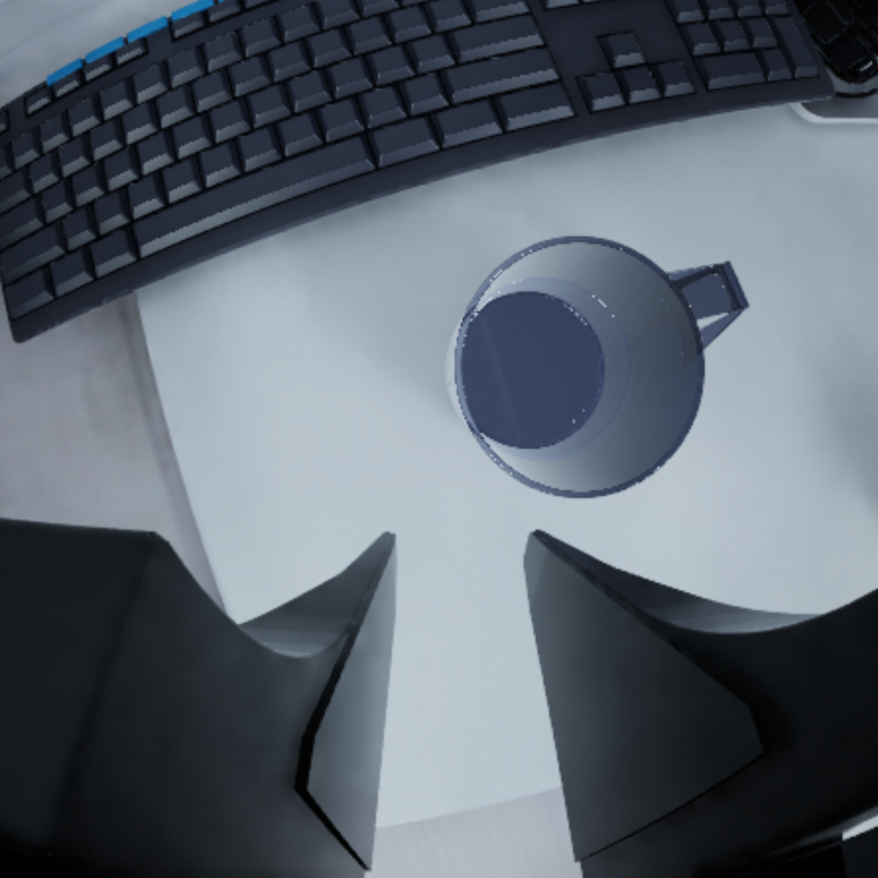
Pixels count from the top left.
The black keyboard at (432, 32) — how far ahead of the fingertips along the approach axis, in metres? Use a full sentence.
Looking down the gripper's axis, the fingertips are behind the black keyboard at (432, 32) by 0.202 metres.

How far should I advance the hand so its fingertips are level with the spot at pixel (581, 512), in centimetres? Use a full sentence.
Only counting the approach direction, the spot at pixel (581, 512) is forward of the fingertip plane by 8.7 centimetres.

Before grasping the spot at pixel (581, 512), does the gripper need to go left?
Nope.

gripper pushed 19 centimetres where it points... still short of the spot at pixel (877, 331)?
Nope.

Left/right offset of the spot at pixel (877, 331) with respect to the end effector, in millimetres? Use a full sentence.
Laterally, the spot at pixel (877, 331) lies away from the gripper tips by 239 millimetres to the right.

